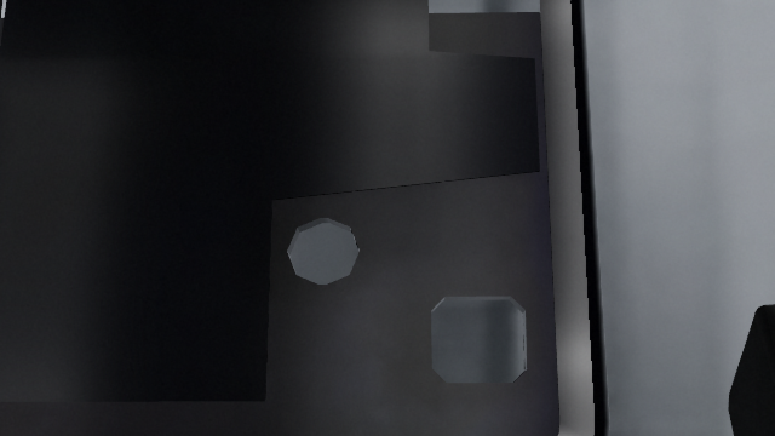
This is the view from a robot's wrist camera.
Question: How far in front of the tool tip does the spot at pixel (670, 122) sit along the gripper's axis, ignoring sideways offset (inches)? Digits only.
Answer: 4.8

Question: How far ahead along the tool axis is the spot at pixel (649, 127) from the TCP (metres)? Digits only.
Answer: 0.121

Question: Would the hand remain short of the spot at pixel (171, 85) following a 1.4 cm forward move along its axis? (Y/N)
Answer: Y

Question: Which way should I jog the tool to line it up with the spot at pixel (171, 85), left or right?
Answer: left

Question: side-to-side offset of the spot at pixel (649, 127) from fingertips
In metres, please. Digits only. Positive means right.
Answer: 0.072

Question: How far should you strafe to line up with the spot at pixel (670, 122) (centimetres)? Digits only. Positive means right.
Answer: 7.7

